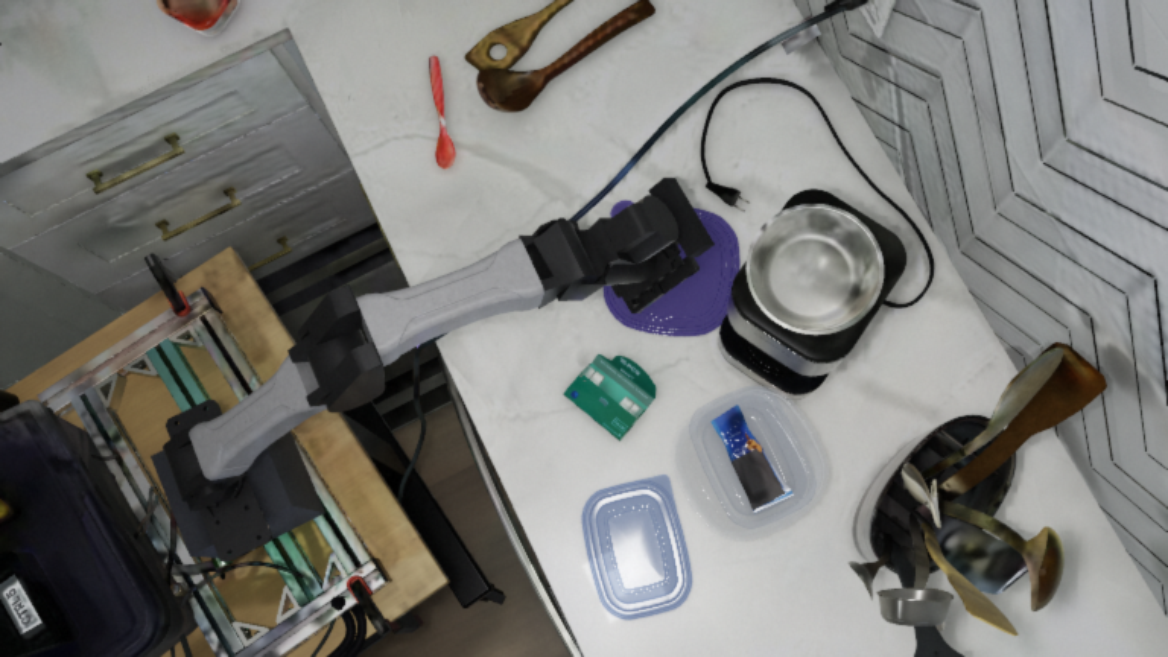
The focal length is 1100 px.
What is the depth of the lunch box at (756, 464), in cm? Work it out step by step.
Actual span ~ 15.7 cm
Endpoints: (722, 396), (783, 518)
Apparent span = sqrt((783 - 722)**2 + (518 - 396)**2) = 136 px
Depth = focal length * actual span / apparent span = 1100 * 15.7 / 136 = 127.0 cm
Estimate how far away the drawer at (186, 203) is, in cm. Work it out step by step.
Actual span ~ 52.9 cm
Endpoints: (50, 271), (331, 133)
Apparent span = sqrt((331 - 50)**2 + (271 - 133)**2) = 313 px
Depth = focal length * actual span / apparent span = 1100 * 52.9 / 313 = 185.9 cm
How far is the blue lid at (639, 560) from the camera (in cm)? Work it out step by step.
Actual span ~ 16.2 cm
Endpoints: (620, 483), (653, 615)
Apparent span = sqrt((653 - 620)**2 + (615 - 483)**2) = 136 px
Depth = focal length * actual span / apparent span = 1100 * 16.2 / 136 = 131.0 cm
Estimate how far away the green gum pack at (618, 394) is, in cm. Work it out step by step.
Actual span ~ 9.1 cm
Endpoints: (585, 367), (641, 413)
Apparent span = sqrt((641 - 585)**2 + (413 - 367)**2) = 72 px
Depth = focal length * actual span / apparent span = 1100 * 9.1 / 72 = 139.0 cm
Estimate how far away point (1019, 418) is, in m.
1.17
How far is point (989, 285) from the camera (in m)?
1.32
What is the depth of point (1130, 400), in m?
1.13
